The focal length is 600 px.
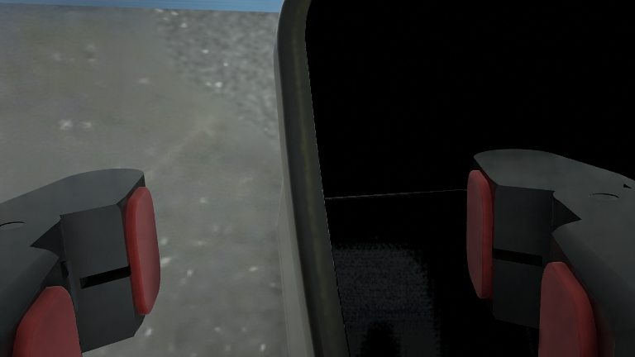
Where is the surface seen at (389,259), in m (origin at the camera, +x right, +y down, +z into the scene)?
(0.050, 0.056, 0.418)

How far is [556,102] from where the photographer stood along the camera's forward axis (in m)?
0.345

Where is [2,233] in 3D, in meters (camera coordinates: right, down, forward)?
(-0.068, 0.012, 0.129)

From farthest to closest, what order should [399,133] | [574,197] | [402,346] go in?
[402,346] > [399,133] > [574,197]

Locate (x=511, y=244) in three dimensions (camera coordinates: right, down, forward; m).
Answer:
(0.050, 0.017, 0.155)

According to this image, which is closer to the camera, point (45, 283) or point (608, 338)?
point (608, 338)

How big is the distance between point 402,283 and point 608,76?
0.186 meters

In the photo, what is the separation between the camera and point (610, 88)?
32.1 centimetres

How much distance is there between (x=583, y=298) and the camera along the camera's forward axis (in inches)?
3.68

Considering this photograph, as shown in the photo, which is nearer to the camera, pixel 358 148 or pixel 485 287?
pixel 485 287

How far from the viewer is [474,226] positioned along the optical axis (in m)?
0.175

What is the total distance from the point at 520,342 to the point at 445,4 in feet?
0.855

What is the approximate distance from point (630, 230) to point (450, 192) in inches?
13.38

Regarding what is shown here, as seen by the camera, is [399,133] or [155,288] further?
[399,133]

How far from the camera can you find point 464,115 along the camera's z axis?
0.348 m

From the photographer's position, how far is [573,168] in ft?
0.549

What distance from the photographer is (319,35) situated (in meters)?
0.244

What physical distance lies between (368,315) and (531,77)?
0.186 m

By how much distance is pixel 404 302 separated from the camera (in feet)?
1.340

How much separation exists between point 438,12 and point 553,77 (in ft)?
0.316

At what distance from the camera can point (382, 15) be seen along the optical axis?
257 mm

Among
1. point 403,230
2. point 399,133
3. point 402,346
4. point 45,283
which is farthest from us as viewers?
point 403,230

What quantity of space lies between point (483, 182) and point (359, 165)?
0.755 feet
